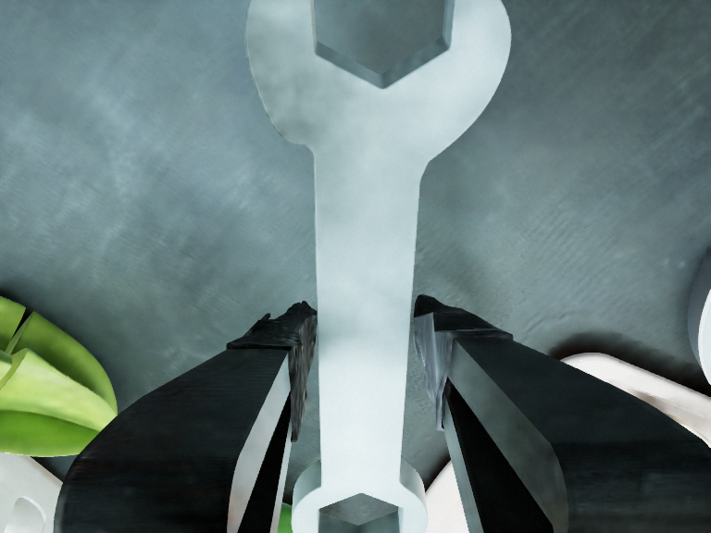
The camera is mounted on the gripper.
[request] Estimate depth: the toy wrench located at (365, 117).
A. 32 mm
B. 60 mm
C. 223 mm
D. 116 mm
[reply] D.
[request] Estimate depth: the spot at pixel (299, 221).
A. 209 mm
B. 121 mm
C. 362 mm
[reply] A.
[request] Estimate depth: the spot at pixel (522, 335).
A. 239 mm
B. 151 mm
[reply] A.
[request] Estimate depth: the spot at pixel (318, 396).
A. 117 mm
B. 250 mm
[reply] B.
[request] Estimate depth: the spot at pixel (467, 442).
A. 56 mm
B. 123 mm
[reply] B.
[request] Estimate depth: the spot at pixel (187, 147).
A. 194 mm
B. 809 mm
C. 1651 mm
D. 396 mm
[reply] A.
